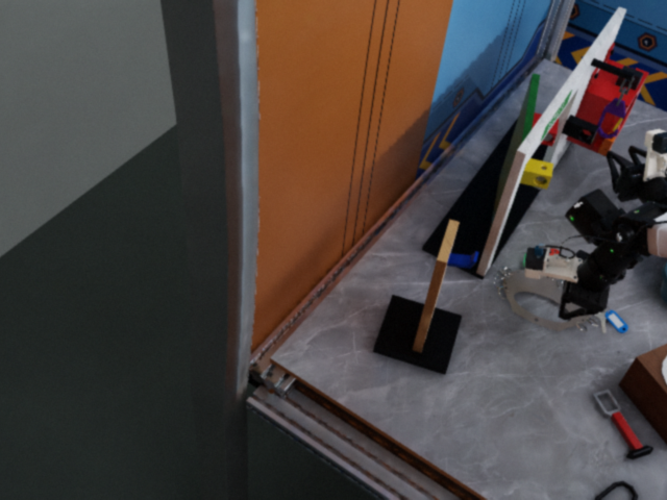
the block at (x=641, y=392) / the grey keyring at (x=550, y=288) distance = 0.26 meters
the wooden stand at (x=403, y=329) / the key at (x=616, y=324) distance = 0.40 meters
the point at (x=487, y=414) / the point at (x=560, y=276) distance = 0.26 meters
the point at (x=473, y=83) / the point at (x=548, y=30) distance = 0.37 meters
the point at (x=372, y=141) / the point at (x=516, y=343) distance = 0.44 meters
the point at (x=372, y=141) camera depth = 1.48 meters
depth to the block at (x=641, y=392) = 1.42 meters
